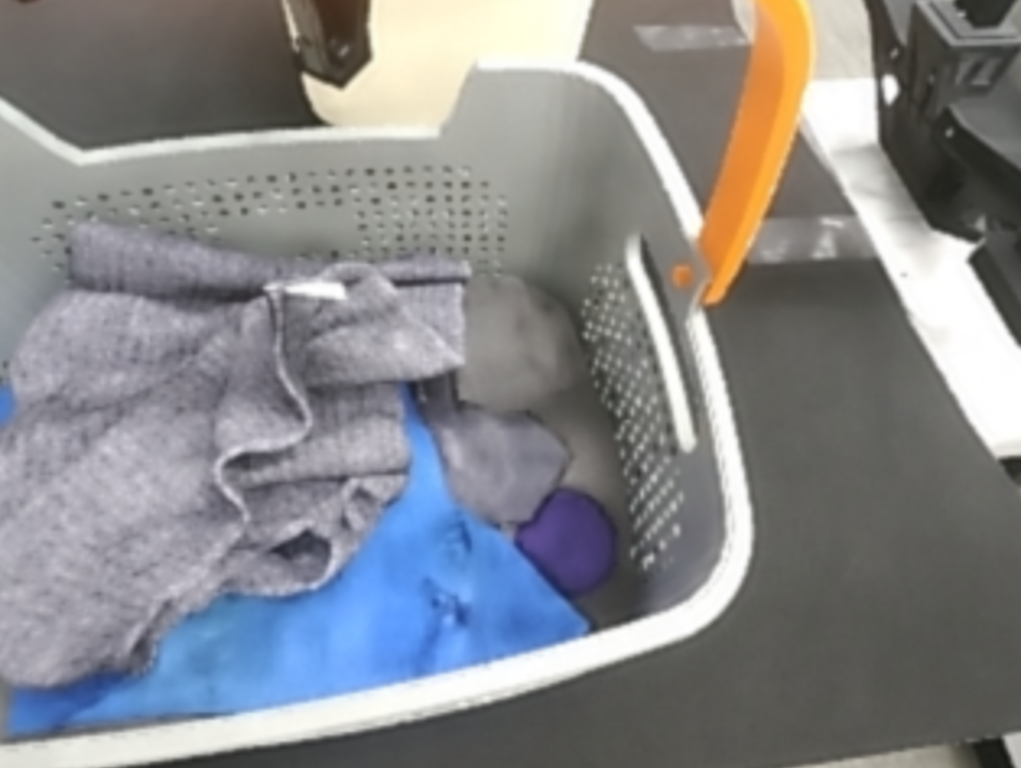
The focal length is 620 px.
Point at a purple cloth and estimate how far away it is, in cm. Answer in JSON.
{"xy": [590, 551], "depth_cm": 32.6}
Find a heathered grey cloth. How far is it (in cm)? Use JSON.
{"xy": [108, 476], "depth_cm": 25.0}
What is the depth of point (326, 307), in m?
0.308
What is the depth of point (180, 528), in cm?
25.1
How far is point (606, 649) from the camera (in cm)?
18.6
